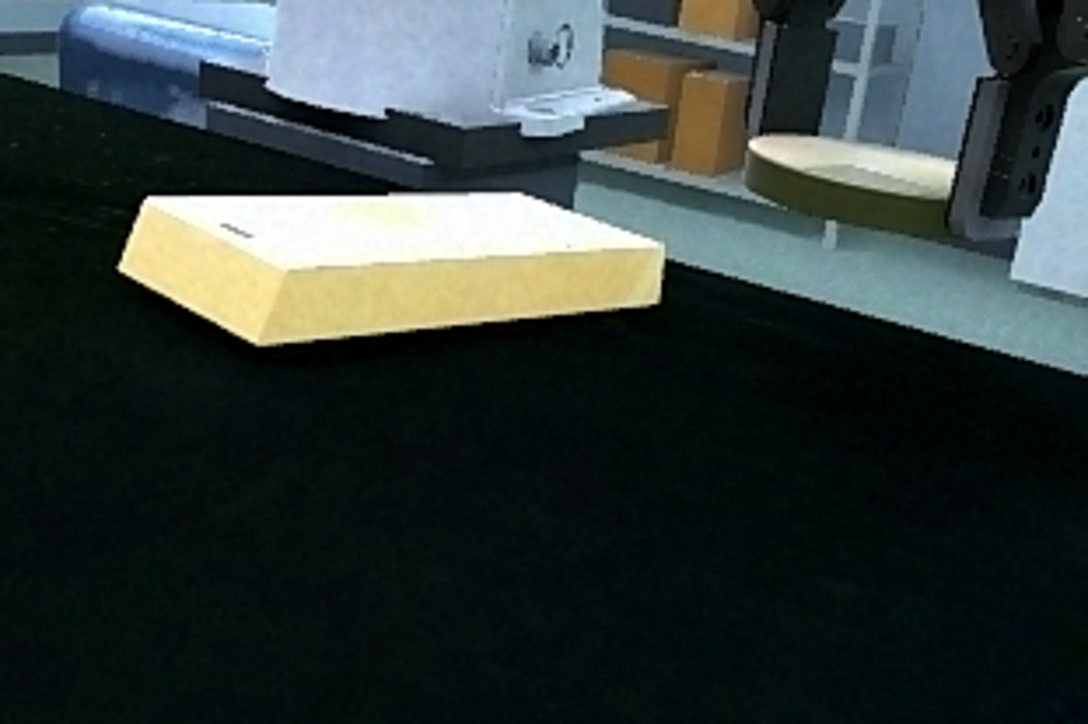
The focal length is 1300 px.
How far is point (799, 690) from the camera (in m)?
0.23
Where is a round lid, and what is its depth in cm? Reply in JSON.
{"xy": [827, 166], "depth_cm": 33.2}
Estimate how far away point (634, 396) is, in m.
0.36
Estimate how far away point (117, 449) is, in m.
0.28
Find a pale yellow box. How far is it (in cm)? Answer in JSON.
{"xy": [334, 278], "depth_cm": 34.3}
